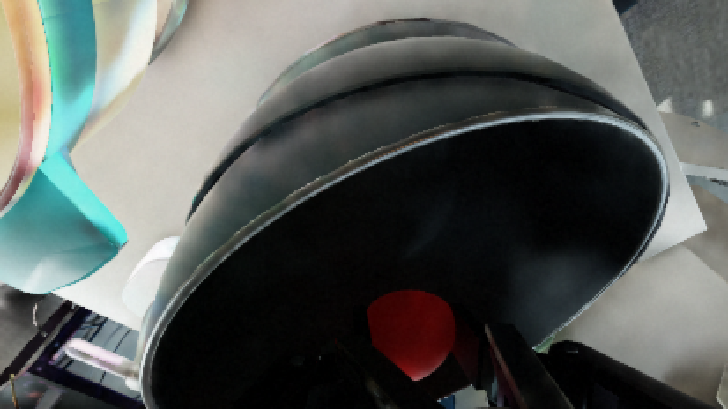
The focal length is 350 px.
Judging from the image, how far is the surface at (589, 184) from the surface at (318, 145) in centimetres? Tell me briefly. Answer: Close to 11.1 centimeters.
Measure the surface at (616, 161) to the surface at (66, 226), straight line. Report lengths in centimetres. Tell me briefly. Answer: Looks like 14.7 centimeters.
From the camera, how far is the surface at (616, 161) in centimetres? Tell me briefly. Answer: 10.8 centimeters.
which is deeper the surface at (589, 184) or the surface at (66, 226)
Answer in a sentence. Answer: I think the surface at (589, 184).
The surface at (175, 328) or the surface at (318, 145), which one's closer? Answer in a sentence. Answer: It's the surface at (318, 145).
